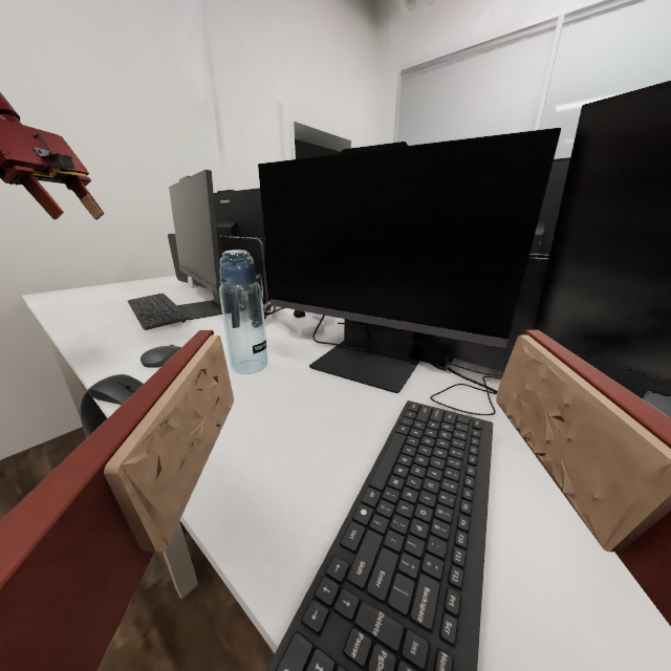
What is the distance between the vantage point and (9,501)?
46.47 inches

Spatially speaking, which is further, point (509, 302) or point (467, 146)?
point (509, 302)

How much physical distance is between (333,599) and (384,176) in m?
0.585

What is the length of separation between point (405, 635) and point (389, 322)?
1.522ft

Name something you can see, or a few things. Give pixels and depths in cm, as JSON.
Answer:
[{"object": "clear water bottle", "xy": [245, 358], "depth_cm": 61.3}, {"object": "dark grey keyboard", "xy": [413, 554], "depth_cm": 27.7}, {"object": "black monitor", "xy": [401, 212], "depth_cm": 51.6}]

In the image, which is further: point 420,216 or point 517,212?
point 420,216

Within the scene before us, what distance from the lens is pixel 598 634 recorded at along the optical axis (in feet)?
0.775

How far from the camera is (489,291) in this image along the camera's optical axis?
19.23 inches

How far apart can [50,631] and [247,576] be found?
320 millimetres

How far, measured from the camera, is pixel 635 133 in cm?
34.9

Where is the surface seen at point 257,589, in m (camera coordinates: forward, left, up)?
(0.265, 0.073, -0.237)

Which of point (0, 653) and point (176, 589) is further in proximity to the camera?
point (176, 589)

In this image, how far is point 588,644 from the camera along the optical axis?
231mm

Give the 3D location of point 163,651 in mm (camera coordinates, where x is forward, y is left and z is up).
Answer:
(770, 468, -858)

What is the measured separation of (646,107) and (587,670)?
569 millimetres

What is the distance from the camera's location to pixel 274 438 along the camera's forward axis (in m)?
0.449

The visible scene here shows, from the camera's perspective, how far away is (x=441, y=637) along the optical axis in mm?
222

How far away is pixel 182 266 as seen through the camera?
1184 mm
